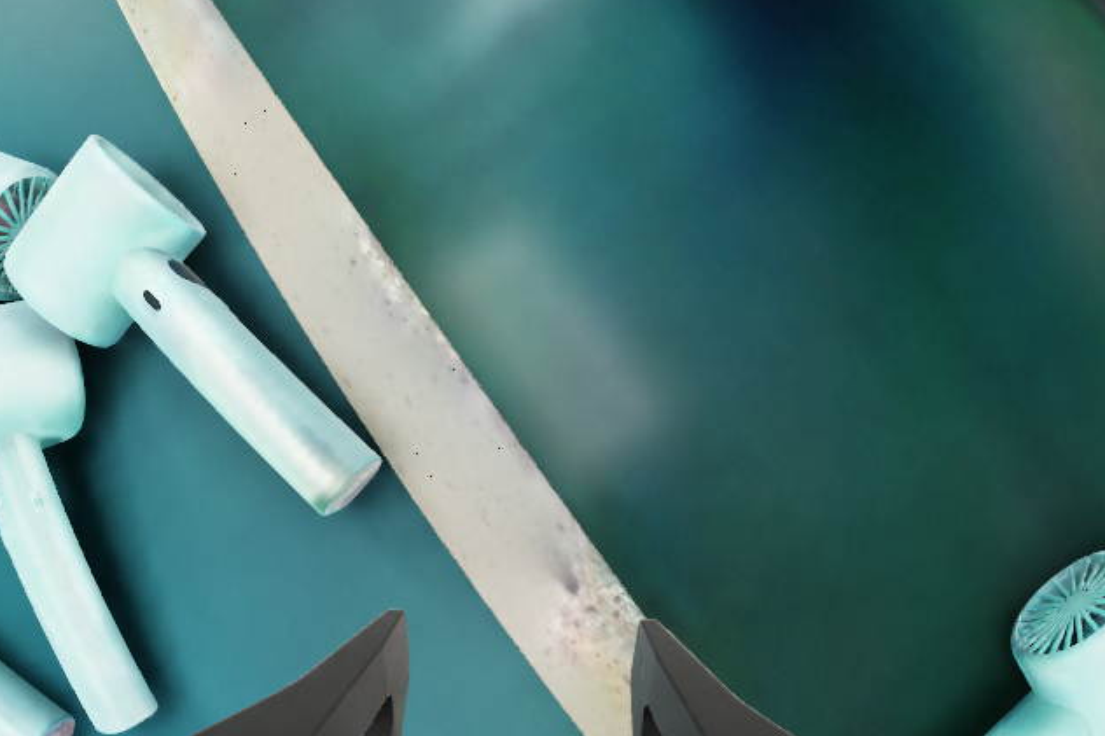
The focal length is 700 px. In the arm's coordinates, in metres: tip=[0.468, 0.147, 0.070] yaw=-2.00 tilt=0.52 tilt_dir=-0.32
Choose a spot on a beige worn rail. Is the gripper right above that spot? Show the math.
Beige worn rail: at (254, 158)
Where the gripper would land: (545, 577)
Error right in the image ≈ -0.110 m
Error up in the image ≈ 0.139 m
Image right, in the arm's axes = (cos(yaw), sin(yaw)) = (cos(-2.00), sin(-2.00)) = (-0.416, -0.909)
Image up, in the arm's axes = (-sin(yaw), cos(yaw)) = (0.909, -0.416)
Move = error right * image right + error up * image up = -0.110 * (-0.416, -0.909) + 0.139 * (0.909, -0.416) = (0.172, 0.042) m
Goal = tip + move = (0.468, 0.147) + (0.172, 0.042) = (0.640, 0.189) m
Distance to move = sqrt(0.172^2 + 0.042^2) = 0.177 m
Lined up (within 0.02 m)? 0.177 >= 0.02, so no
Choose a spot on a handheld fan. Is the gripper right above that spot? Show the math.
Handheld fan: at (114, 268)
Where the gripper would land: (545, 577)
Error right in the image ≈ -0.134 m
Error up in the image ≈ 0.086 m
Image right, in the arm's axes = (cos(yaw), sin(yaw)) = (cos(-2.00), sin(-2.00)) = (-0.416, -0.909)
Image up, in the arm's axes = (-sin(yaw), cos(yaw)) = (0.909, -0.416)
Move = error right * image right + error up * image up = -0.134 * (-0.416, -0.909) + 0.086 * (0.909, -0.416) = (0.134, 0.086) m
Goal = tip + move = (0.468, 0.147) + (0.134, 0.086) = (0.602, 0.233) m
Distance to move = sqrt(0.134^2 + 0.086^2) = 0.159 m
Lined up (within 0.02 m)? 0.159 >= 0.02, so no
